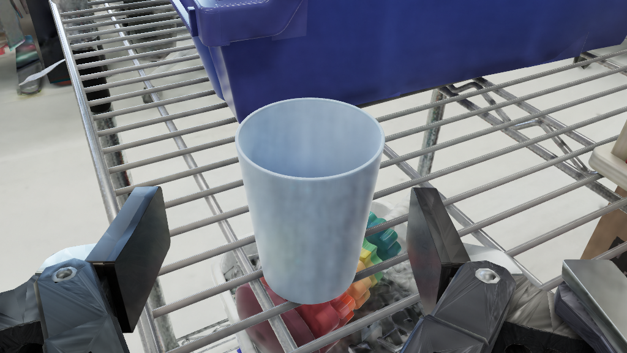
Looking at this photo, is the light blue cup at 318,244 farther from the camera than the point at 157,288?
no

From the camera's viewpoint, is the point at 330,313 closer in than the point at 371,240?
yes

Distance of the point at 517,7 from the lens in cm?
about 30.4 cm

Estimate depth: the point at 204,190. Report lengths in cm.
about 23.6 cm

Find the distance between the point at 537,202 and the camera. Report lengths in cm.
about 23.3 cm

